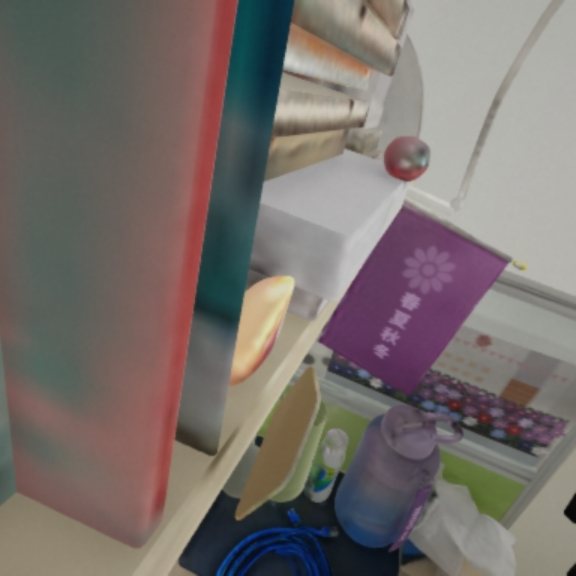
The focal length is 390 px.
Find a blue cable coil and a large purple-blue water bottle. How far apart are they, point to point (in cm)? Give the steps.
Blue cable coil: at (330, 533), depth: about 57.4 cm
Large purple-blue water bottle: at (374, 483), depth: about 52.4 cm
Difference across the image: about 11.5 cm
Depth difference = 57.4 - 52.4 = 5.0 cm
Total distance = sqrt(difference across the image^2 + depth difference^2) = sqrt(11.5^2 + 5.0^2) = 12.5 cm
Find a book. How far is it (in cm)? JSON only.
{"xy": [59, 110], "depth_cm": 4.6}
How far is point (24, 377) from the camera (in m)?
0.066
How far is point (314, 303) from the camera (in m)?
0.158
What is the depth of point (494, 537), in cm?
54.6
